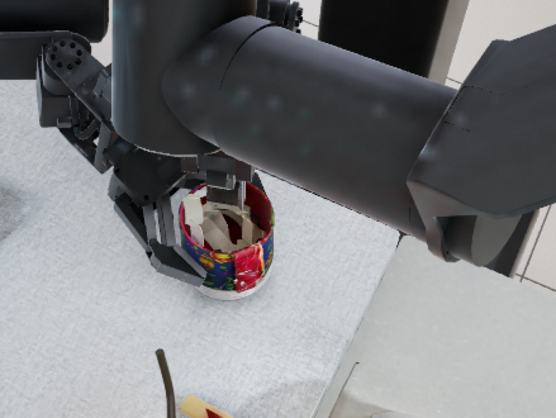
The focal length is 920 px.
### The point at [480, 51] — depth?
roughly 204.0 cm

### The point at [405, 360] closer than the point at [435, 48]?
yes

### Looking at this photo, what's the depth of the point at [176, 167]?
roughly 80.7 cm

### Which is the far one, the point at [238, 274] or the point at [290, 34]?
the point at [238, 274]

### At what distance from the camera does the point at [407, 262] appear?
roughly 89.0 cm

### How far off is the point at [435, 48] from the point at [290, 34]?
roughly 63.0 cm

